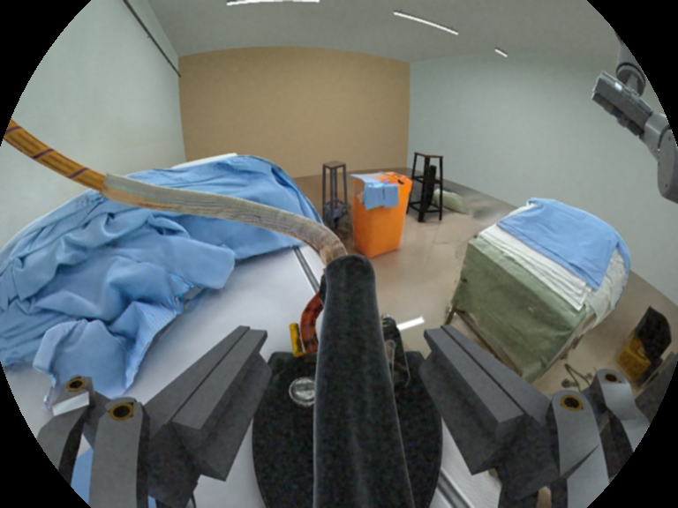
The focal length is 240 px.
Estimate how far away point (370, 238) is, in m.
1.91
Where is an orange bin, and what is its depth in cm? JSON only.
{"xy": [373, 215], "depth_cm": 179.8}
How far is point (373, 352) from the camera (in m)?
0.09
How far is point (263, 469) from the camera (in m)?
0.11
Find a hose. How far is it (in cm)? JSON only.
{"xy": [100, 182], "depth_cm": 11.7}
